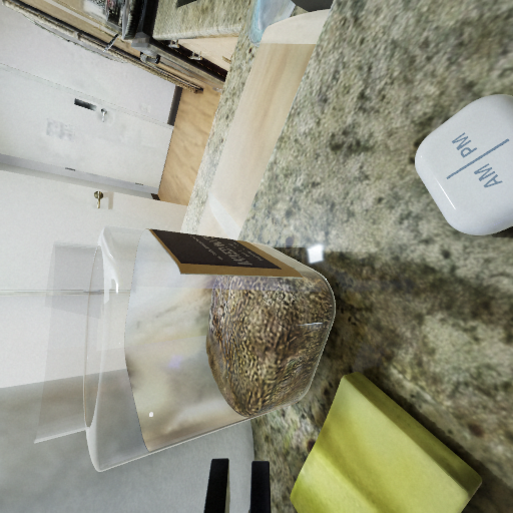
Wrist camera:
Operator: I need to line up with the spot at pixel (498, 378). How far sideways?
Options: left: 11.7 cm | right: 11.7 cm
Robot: right: 11.7 cm
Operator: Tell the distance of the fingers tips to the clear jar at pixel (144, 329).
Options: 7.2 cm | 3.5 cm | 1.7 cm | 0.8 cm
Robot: 7.2 cm
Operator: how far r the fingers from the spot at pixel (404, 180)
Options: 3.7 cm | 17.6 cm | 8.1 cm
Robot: 17.6 cm
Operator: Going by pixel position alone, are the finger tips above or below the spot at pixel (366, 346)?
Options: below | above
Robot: below
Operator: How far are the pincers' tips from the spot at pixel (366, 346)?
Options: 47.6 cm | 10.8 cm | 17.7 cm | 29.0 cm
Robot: 10.8 cm
